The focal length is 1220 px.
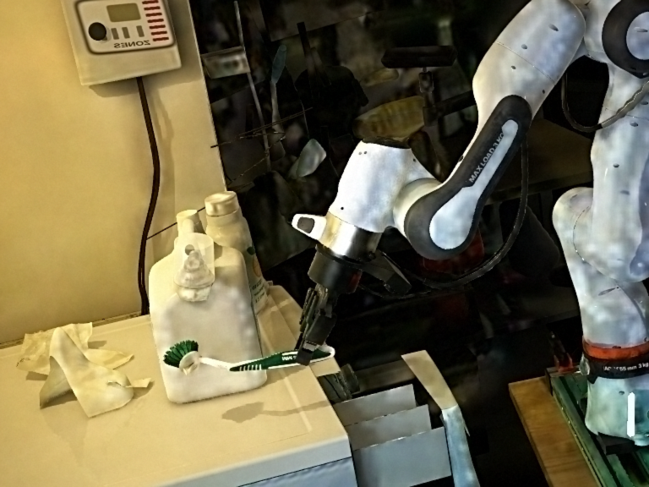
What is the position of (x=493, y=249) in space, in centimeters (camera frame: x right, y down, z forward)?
(49.9, 1.9, 361.6)

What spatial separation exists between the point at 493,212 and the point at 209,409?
6.060 ft

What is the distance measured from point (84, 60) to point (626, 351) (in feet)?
3.642

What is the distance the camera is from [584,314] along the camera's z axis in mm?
1960

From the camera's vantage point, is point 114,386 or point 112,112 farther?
point 112,112

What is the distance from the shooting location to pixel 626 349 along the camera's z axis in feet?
6.356

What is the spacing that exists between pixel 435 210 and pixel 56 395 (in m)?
0.784

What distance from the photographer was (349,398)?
2100 millimetres

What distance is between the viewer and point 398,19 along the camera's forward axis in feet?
11.100

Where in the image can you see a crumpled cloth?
[77,368]

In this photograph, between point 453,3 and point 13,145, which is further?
point 453,3

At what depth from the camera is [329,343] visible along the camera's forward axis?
2890 mm

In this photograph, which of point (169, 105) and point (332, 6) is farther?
point (332, 6)

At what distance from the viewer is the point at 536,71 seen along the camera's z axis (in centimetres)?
174.8

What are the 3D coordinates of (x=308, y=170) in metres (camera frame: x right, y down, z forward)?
(-0.034, -0.159, 2.665)

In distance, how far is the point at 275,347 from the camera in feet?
6.936

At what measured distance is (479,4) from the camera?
11.232 feet

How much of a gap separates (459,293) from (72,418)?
1.184 meters
